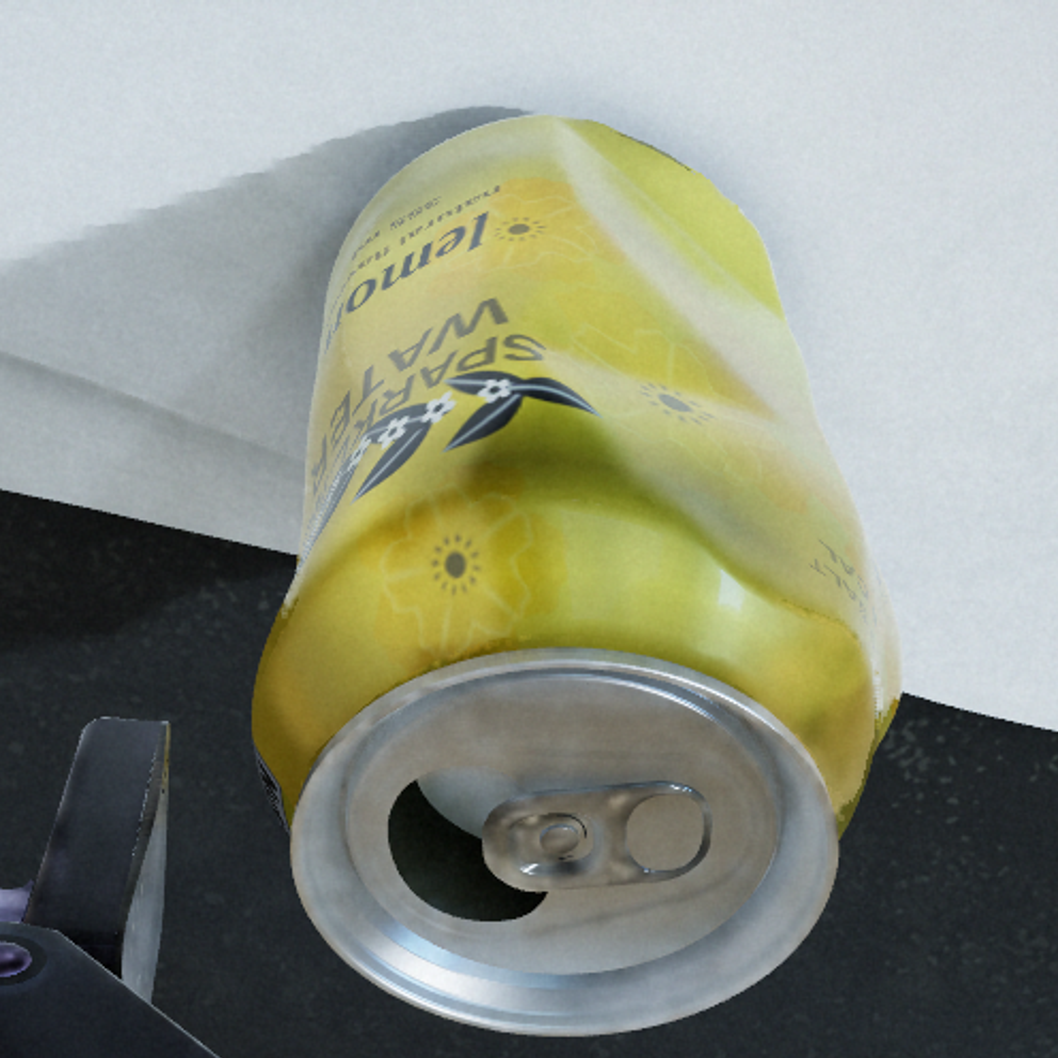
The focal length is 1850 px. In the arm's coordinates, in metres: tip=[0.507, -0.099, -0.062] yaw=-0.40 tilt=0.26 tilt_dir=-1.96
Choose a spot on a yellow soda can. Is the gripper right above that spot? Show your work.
Yellow soda can: at (538, 357)
Going straight down, the gripper lands at: (636, 755)
Offset right in the picture ≈ -0.011 m
Offset up in the picture ≈ 0.023 m
Picture right, in the arm's axes = (cos(yaw), sin(yaw)) = (cos(-0.40), sin(-0.40)) = (0.921, -0.389)
Picture up, in the arm's axes = (-sin(yaw), cos(yaw)) = (0.389, 0.921)
Move = offset right · picture right + offset up · picture up = -0.011 · (0.921, -0.389) + 0.023 · (0.389, 0.921) = (-0.001, 0.025) m
New position = tip + move = (0.507, -0.099) + (-0.001, 0.025) = (0.506, -0.074) m
Distance to move = √((-0.001)² + 0.025²) = 0.025 m
Lined up (within 0.02 m)? 0.025 ≥ 0.02, so no
